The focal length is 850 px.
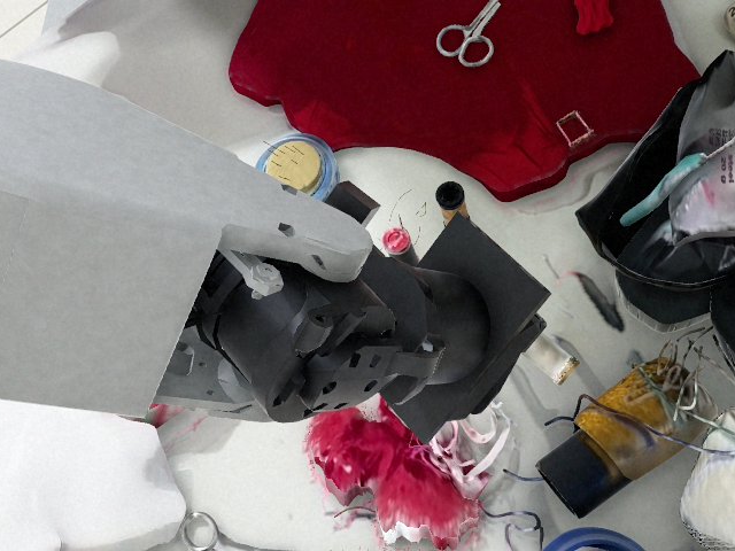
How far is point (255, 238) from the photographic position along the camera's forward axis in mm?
289

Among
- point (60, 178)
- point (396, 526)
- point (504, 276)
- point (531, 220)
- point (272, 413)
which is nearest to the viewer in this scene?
point (60, 178)

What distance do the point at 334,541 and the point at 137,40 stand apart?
44.8 centimetres

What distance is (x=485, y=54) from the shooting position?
647 millimetres

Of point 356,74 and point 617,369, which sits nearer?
point 617,369

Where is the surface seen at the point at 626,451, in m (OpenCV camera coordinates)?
(0.154, 0.105, 0.504)

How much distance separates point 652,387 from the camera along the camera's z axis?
513 millimetres

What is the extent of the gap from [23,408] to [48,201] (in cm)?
38.1

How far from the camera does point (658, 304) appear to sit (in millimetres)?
513

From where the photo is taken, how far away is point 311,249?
0.299 metres

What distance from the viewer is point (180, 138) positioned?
1.037ft

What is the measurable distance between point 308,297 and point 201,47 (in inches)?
18.43

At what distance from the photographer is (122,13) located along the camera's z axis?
0.738 metres

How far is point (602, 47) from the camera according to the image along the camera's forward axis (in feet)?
2.047

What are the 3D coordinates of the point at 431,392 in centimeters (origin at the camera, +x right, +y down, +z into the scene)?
(3.3, 6.0, 43.5)

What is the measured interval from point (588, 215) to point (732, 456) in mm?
161

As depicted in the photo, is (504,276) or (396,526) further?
(396,526)
